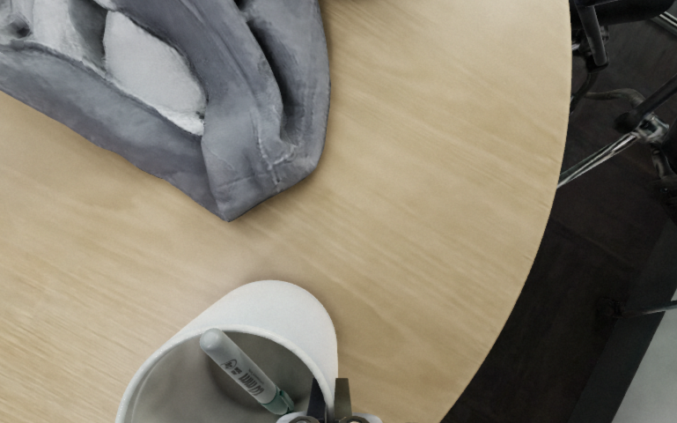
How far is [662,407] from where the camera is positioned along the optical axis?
787 millimetres

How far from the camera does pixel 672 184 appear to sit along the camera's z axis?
1.807 ft

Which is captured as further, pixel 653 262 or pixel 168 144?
pixel 653 262

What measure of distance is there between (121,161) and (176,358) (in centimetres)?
15.5

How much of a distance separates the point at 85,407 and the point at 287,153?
0.766ft

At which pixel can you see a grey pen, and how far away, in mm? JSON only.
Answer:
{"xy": [225, 352], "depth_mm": 113}

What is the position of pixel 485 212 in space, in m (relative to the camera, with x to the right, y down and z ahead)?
(0.116, 0.002, 0.239)

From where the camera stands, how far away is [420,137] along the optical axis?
0.242m

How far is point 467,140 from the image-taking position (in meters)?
0.244

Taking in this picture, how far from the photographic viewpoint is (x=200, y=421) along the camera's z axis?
17.1 cm

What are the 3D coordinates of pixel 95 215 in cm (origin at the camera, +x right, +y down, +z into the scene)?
(-18.1, 0.4, 22.3)

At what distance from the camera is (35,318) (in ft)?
0.699

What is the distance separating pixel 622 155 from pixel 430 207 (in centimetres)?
127.1

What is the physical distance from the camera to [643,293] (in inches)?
39.24

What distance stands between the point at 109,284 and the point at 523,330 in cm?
116.0

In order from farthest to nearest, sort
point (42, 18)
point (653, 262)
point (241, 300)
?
point (653, 262), point (42, 18), point (241, 300)

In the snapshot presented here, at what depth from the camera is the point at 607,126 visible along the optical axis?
1090mm
